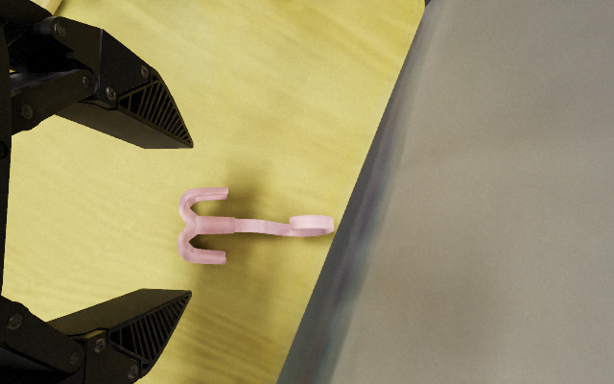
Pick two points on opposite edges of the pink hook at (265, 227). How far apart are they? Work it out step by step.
True size ≈ 10.4 cm
Opposite edges: (187, 225), (333, 229)
Size in pixels = √((333 - 187)² + (229 - 225)²) = 146 px
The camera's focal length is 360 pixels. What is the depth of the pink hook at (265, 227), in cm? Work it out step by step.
Depth = focal length · true size / size in pixels = 360 · 10.4 / 146 = 25.6 cm
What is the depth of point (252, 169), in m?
0.299
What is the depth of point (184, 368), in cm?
27.5
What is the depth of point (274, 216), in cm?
30.0
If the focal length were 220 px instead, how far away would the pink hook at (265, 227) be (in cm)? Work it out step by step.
Depth = focal length · true size / size in pixels = 220 · 10.4 / 146 = 15.7 cm
